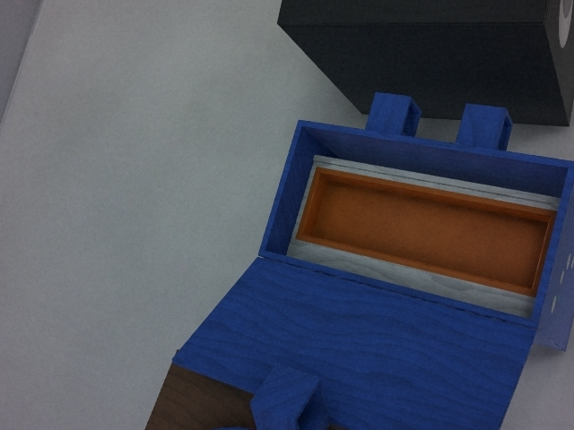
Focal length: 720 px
- Which is farther away in this picture, the blue box seen at column 372, row 312 or pixel column 246, row 153?
a) pixel column 246, row 153
b) the blue box seen at column 372, row 312
- a
- Is the separation between pixel column 464, row 233 and the camera under 400 millimetres?
a) No
b) Yes
- b
- Can you tell me which is farther away, pixel column 444, row 349 or pixel column 322, row 159?
a) pixel column 322, row 159
b) pixel column 444, row 349
- a
